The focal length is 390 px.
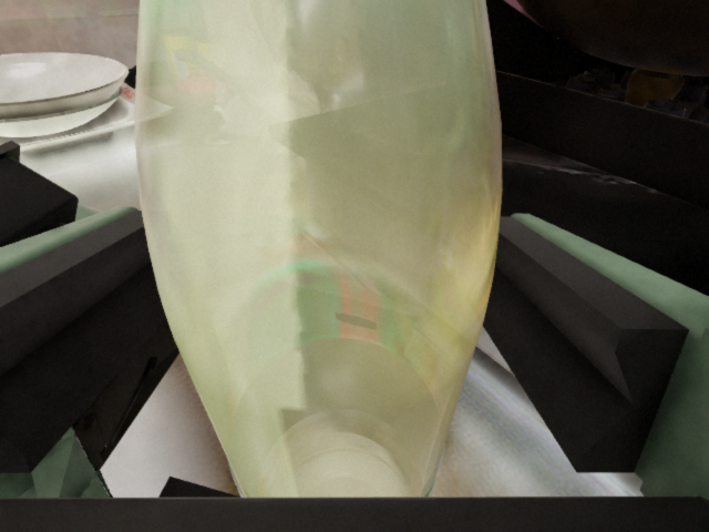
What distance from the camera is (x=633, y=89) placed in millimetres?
306

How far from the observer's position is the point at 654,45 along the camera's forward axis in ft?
0.73

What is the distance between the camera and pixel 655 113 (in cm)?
22.6

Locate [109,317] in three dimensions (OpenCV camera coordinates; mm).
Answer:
(-43, 9, 69)

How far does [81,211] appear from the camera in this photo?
130mm

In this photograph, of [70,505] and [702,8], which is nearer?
[70,505]

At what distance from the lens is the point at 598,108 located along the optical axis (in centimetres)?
24.8

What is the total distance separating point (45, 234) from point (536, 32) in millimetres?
347

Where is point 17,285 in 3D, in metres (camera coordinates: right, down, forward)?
(-0.043, 0.002, 0.049)

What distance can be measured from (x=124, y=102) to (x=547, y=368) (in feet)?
2.25

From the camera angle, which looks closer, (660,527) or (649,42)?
(660,527)

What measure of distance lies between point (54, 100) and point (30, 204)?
1.554ft

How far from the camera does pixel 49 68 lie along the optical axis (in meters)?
0.58

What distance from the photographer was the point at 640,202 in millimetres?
228

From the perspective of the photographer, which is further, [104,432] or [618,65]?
[618,65]

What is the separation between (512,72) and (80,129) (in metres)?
0.54

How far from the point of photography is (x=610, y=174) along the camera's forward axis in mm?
256
